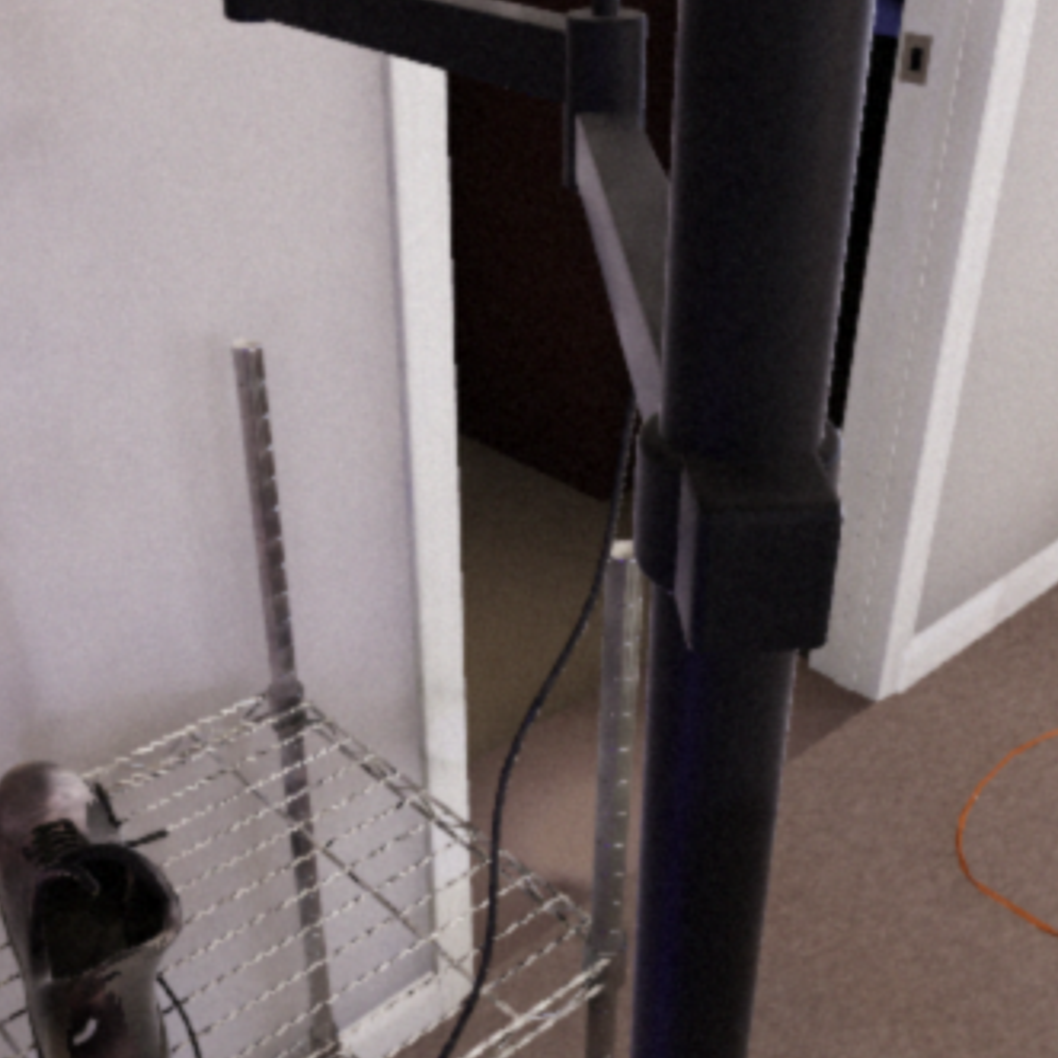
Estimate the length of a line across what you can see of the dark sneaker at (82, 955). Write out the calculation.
True span ≈ 9.8 cm
Opposite edges: (19, 967), (175, 939)
Apparent span = √((175 − 19)² + (967 − 939)²) = 158 px
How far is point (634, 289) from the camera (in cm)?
30.7
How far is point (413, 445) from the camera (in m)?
1.182
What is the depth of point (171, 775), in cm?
116.7
